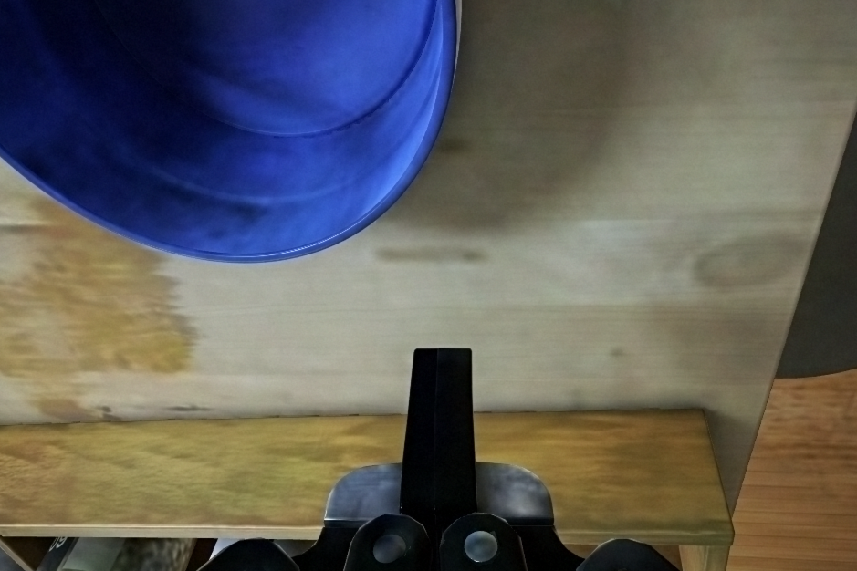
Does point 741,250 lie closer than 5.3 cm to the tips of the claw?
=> no
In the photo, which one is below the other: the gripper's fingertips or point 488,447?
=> point 488,447
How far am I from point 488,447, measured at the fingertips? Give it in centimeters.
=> approx. 10.9 cm
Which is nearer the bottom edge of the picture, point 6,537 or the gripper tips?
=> point 6,537
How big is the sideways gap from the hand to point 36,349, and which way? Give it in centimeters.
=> 16.1 cm left
